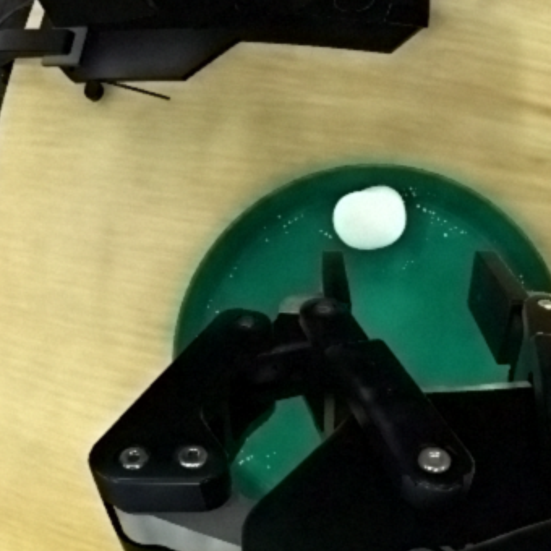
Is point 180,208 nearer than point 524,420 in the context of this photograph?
No

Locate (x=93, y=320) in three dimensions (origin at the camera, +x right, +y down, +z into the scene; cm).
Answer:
(-9.6, 2.4, 25.8)

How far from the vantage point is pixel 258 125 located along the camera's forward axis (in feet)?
0.818

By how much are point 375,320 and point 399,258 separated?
31mm

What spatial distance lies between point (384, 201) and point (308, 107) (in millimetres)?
70

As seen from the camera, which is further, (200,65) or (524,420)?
(200,65)

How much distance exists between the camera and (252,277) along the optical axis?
0.801 ft

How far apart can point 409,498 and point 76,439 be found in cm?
23.6

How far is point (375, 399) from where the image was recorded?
3.35 inches

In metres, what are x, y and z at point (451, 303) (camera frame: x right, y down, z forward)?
(0.083, 0.014, 0.234)

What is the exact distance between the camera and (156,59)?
0.249 m

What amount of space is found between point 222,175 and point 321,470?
7.60 inches

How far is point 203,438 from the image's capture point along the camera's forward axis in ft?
0.275

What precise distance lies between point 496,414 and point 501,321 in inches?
2.09

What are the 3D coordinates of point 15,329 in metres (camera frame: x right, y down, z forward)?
(-0.147, 0.032, 0.264)

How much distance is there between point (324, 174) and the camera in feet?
0.733

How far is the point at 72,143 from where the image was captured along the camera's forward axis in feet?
0.855

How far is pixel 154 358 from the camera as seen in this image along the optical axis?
0.254m

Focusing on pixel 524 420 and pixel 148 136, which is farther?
pixel 148 136

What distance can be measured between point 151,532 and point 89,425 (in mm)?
198

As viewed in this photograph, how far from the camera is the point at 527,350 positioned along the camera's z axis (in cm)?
10.6
